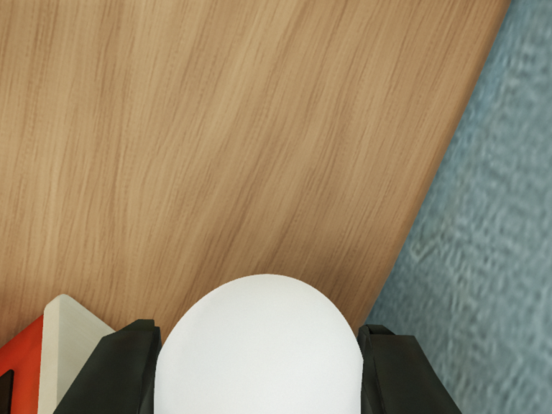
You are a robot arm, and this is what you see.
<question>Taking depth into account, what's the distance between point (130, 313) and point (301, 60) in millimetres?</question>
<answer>Approximately 115mm</answer>
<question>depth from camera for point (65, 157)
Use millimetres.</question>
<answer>Approximately 226mm</answer>
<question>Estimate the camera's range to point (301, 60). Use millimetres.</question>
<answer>Approximately 232mm</answer>
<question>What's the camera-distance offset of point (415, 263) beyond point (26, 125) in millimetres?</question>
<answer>Approximately 67mm</answer>
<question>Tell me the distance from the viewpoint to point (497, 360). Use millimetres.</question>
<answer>Approximately 231mm</answer>
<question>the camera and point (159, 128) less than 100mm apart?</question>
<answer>No</answer>
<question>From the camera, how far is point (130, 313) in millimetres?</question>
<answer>Approximately 261mm</answer>
